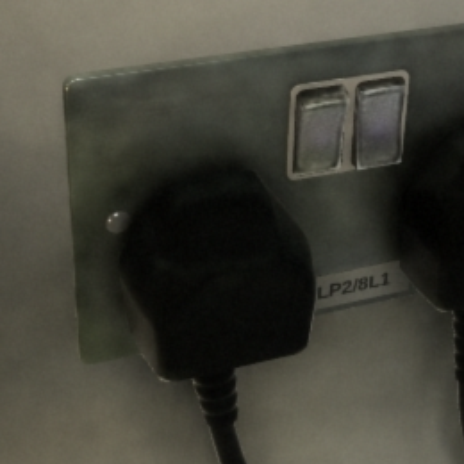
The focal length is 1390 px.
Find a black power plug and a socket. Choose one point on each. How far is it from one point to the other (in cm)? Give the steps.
Black power plug: at (225, 311), depth ≈ 34.2 cm
Socket: at (129, 115), depth ≈ 32.9 cm
Gap in the image plane ≈ 5.2 cm
Depth gap = 34.2 - 32.9 = 1.3 cm
Total distance = sqrt(gap in the image plane^2 + depth gap^2) = sqrt(5.2^2 + 1.3^2) = 5.4 cm
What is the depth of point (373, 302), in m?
0.398
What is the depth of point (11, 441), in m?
0.370
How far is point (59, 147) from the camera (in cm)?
32.9
